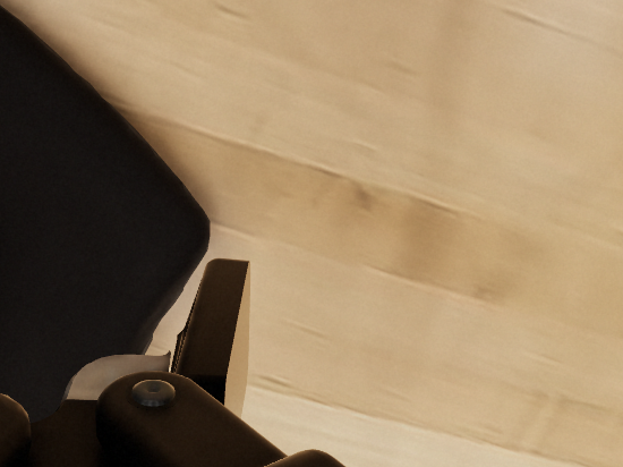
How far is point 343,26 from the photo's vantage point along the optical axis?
26.5cm

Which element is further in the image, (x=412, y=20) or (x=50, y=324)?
(x=50, y=324)

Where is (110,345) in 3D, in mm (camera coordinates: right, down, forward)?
(-56, 31, 285)

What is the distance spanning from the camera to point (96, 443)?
11.1 centimetres

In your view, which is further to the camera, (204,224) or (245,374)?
(204,224)

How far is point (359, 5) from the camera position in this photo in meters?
0.26

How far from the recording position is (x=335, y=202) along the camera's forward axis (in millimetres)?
290

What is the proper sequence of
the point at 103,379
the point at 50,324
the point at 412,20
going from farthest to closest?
the point at 50,324 > the point at 412,20 > the point at 103,379

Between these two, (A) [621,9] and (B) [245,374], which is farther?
(A) [621,9]

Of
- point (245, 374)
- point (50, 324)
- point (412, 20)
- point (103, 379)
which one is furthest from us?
point (50, 324)

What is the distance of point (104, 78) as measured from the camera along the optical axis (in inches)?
10.57

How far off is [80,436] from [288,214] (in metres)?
0.18

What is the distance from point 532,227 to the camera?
0.30 m

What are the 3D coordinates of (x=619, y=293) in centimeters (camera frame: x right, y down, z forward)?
(9.5, 1.8, 31.0)

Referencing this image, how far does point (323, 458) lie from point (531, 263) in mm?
220

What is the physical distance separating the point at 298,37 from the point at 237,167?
0.04m

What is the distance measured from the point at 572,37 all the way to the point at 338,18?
63 mm

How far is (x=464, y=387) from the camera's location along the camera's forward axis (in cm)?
32.5

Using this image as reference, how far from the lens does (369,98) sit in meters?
0.28

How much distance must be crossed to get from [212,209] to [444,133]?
6.9 centimetres

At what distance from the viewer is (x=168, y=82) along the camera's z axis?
10.62 inches

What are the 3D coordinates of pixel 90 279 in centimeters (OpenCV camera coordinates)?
(-6.0, 1.2, 27.5)
